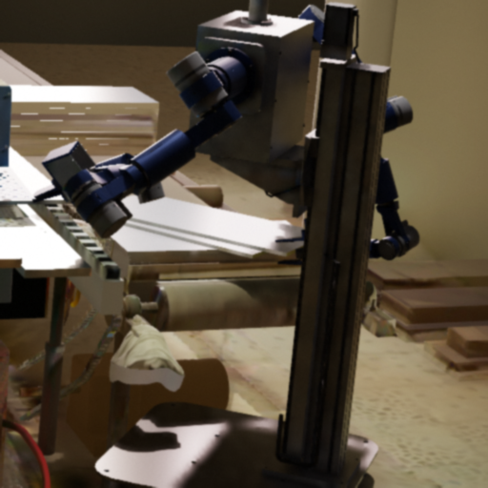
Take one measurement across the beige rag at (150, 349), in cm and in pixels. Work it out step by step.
Physical size ≈ 13.0 cm
Opposite edges: (145, 384), (154, 327)
Apparent size = √((154 − 145)² + (384 − 327)²) = 58 px
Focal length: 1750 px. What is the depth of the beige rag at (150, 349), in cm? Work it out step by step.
Distance from the camera = focal length × physical size / apparent size = 1750 × 13.0 / 58 = 392.2 cm
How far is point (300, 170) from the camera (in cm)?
367.8
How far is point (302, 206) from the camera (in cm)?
373.3
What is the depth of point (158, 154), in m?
3.291
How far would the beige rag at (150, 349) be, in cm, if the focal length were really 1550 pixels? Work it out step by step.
Distance from the camera = focal length × physical size / apparent size = 1550 × 13.0 / 58 = 347.4 cm
